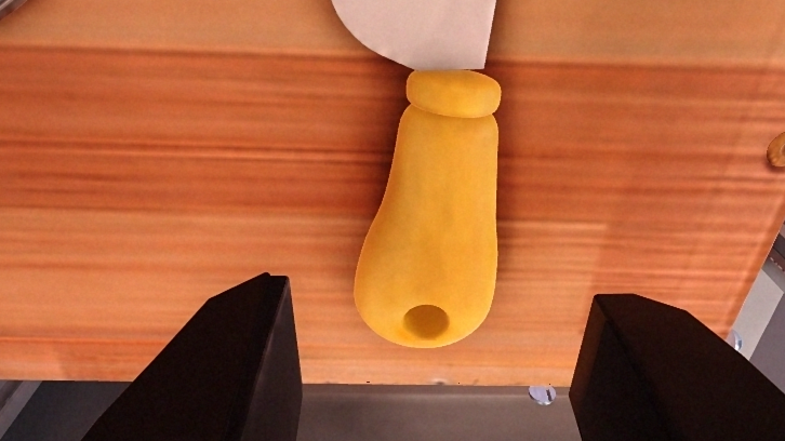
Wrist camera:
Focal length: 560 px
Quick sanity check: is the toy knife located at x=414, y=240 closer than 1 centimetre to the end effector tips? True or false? false
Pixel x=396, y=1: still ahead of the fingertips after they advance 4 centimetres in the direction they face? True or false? false
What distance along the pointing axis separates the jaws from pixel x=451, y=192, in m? 0.022 metres
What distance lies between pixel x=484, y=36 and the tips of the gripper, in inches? 1.9 inches
